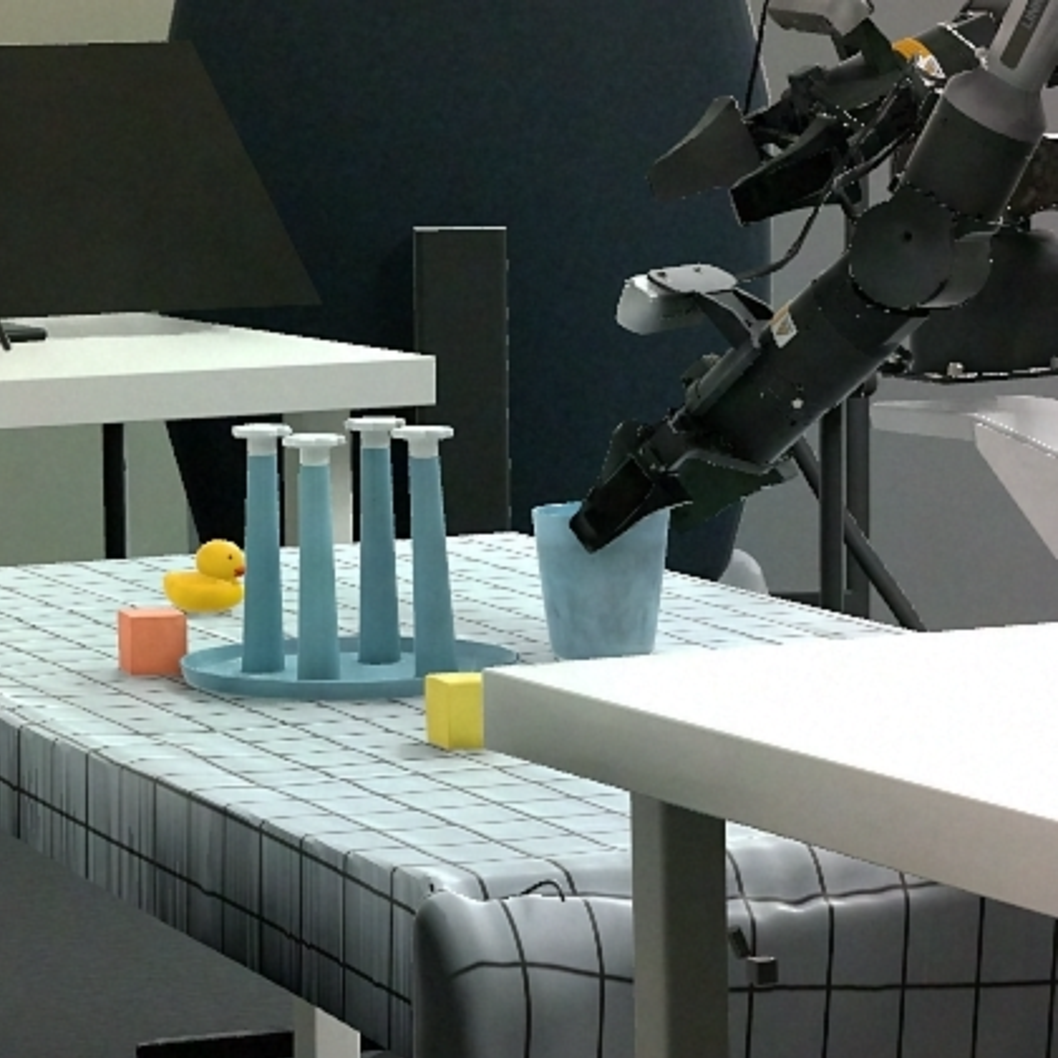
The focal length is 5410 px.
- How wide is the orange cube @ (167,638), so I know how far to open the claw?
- 0.04 m
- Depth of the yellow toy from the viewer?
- 3.21 m
